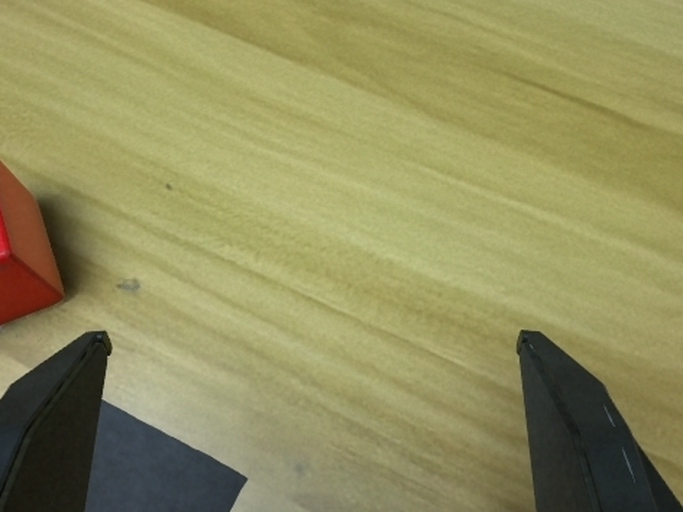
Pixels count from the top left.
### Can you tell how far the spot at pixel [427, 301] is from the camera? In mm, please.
Measured from the camera, the spot at pixel [427, 301] is 218 millimetres away.

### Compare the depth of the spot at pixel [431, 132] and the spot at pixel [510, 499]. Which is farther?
Between the spot at pixel [510, 499] and the spot at pixel [431, 132], the one that lies farther from the camera is the spot at pixel [431, 132].

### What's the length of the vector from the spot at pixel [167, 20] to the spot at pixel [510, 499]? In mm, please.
In the real scene, the spot at pixel [167, 20] and the spot at pixel [510, 499] are separated by 209 millimetres, point to point.

